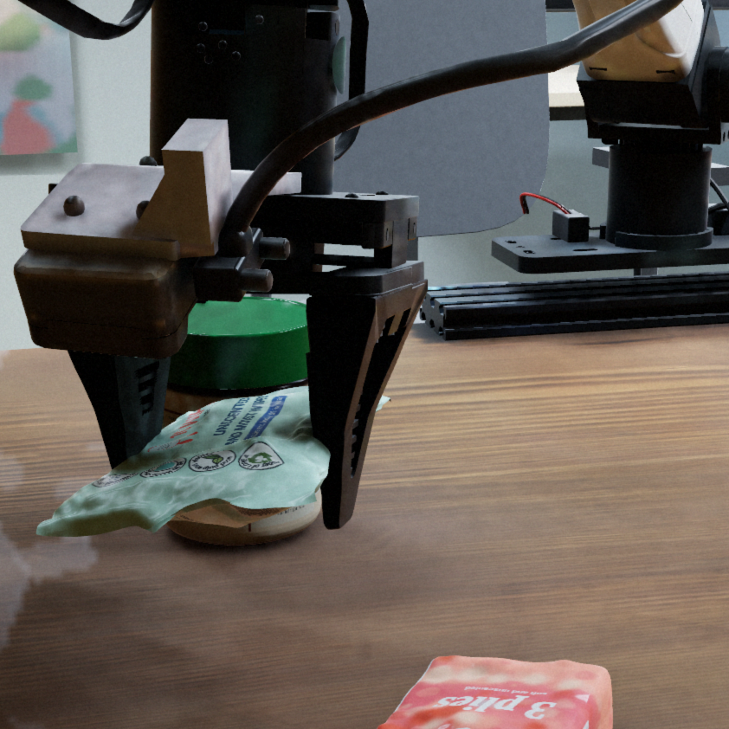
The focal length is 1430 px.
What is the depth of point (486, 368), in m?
0.801
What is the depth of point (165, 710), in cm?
43.4
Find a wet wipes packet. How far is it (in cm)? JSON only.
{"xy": [267, 434], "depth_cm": 44.1}
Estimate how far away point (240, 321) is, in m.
0.550
